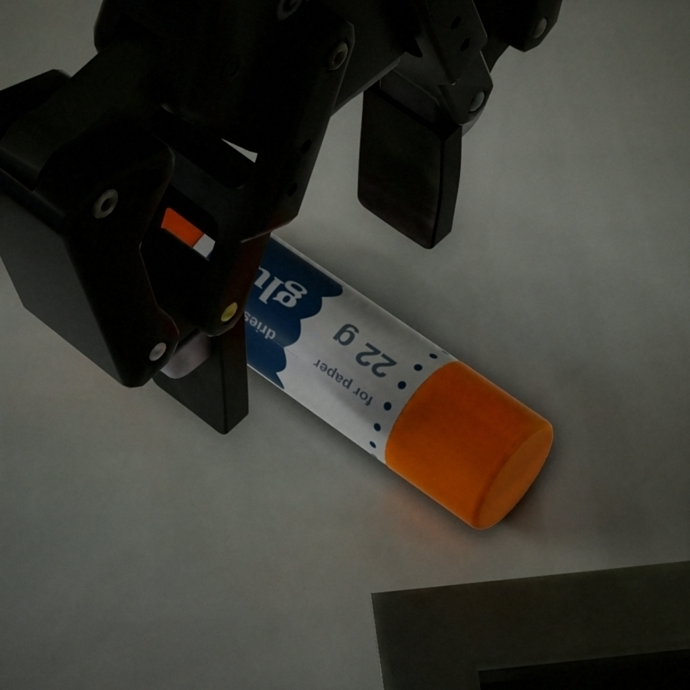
Distance (the surface at (x=253, y=127), the glue stick at pixel (x=327, y=356)):
3.7in
range to the glue stick at pixel (x=327, y=356):
16.2in
the surface at (x=507, y=251) observed depth:
18.1in
camera range to the surface at (x=403, y=635):
15.7in
the surface at (x=253, y=127) observed depth:
12.8in
the surface at (x=116, y=115) compared to the surface at (x=620, y=579), nearer:
The surface at (x=116, y=115)
